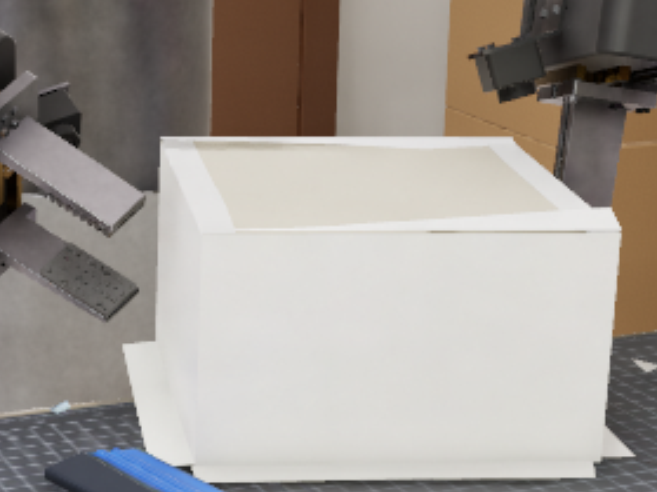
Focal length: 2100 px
Input: What's the difference between how far the spot at pixel (x=15, y=330) is and how far the spot at pixel (x=542, y=238) is from the camera?
Options: 0.201 m | 0.368 m
Output: 0.368 m
Input: What's the difference between how far the spot at pixel (x=102, y=151) is and how far the spot at pixel (x=502, y=217) is from the camera?
Options: 0.344 m | 0.168 m | 0.240 m
Output: 0.344 m
Input: What's the difference between how far the spot at pixel (x=62, y=314) is and how far the spot at pixel (x=455, y=333) is from the camera?
Options: 1.412 m | 0.710 m | 0.180 m | 0.358 m
Output: 0.358 m
Input: What is the distance between the camera and the spot at pixel (x=114, y=446)?
Options: 0.834 m | 1.472 m
Output: 0.834 m
Input: Length of the straight line joining the spot at pixel (x=62, y=314) and the spot at pixel (x=502, y=217)?
Options: 0.417 m | 1.990 m | 1.182 m | 0.702 m
Output: 0.417 m
